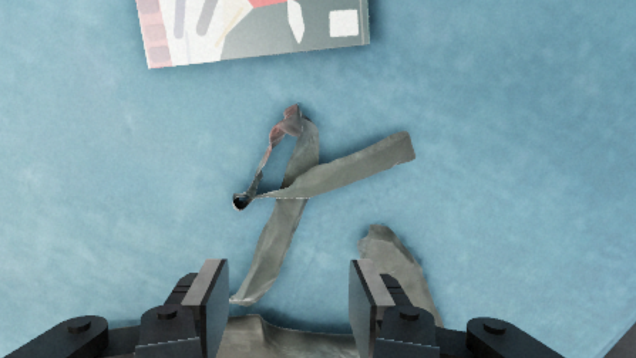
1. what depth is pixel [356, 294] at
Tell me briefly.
It's roughly 13.9 centimetres from the lens.
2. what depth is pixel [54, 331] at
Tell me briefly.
It's roughly 9.7 centimetres from the lens.
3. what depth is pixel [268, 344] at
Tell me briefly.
It's roughly 36.3 centimetres from the lens.
